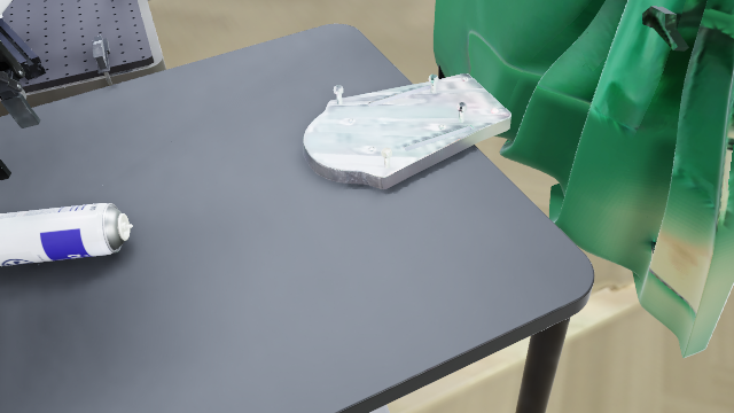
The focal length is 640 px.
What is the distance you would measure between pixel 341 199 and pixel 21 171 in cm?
44.9

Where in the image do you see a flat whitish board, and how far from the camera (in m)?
[414, 124], 0.860 m

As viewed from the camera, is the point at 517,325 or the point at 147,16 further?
the point at 147,16

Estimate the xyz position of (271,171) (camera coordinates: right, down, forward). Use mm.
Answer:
(-126, -46, 840)

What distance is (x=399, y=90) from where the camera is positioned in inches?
36.26

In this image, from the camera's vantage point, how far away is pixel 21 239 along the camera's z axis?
70.4cm

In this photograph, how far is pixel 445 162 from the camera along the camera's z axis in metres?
0.833

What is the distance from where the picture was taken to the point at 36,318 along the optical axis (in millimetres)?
687

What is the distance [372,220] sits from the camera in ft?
2.505

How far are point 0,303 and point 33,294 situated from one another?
0.035m

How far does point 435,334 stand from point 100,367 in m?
0.336

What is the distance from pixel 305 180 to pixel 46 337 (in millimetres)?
345

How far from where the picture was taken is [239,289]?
699 millimetres

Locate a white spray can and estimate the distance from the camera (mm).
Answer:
[31,234], 705 mm

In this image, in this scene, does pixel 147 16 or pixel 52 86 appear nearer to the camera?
pixel 52 86

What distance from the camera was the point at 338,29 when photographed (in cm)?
110.6

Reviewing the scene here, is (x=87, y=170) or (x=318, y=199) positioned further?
(x=87, y=170)

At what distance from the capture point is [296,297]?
686mm

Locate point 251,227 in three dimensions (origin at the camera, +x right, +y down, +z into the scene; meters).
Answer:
(-0.139, 0.025, 0.767)
